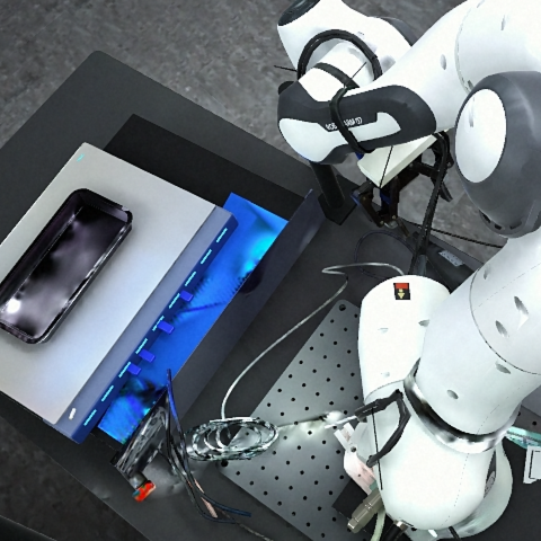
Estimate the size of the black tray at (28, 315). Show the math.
Real span ≈ 23.5 cm
Opposite edges: (9, 332), (108, 199)
Span in the image = √((108 − 9)² + (332 − 199)²) = 166 px
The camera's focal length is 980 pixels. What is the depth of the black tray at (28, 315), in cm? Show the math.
Depth = focal length × real span / span in the image = 980 × 23.5 / 166 = 138.7 cm
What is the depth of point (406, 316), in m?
0.949
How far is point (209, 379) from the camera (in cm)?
143.2
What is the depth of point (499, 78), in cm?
70.3
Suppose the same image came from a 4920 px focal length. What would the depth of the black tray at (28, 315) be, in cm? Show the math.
Depth = focal length × real span / span in the image = 4920 × 23.5 / 166 = 696.5 cm
